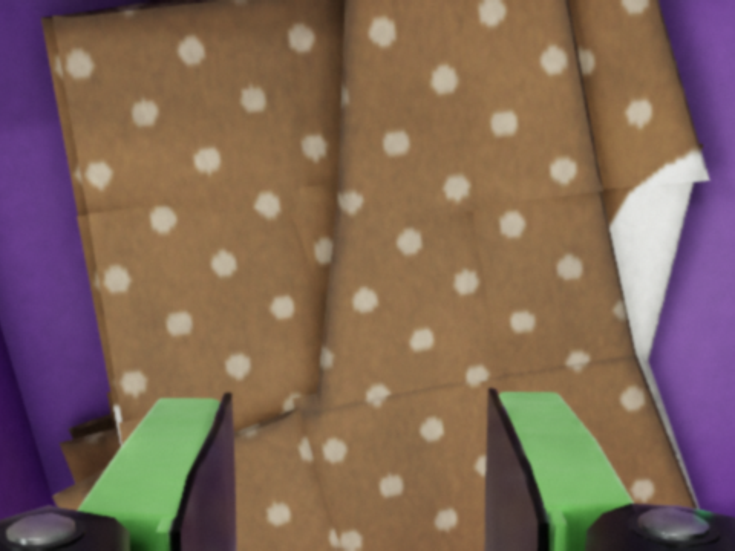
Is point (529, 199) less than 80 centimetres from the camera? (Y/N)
Y
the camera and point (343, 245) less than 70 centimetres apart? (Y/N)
Y
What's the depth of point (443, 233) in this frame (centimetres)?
35.3 centimetres
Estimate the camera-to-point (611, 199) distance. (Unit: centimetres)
35.2 centimetres
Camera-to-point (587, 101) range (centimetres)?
33.8 centimetres
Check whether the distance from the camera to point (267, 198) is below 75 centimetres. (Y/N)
Y
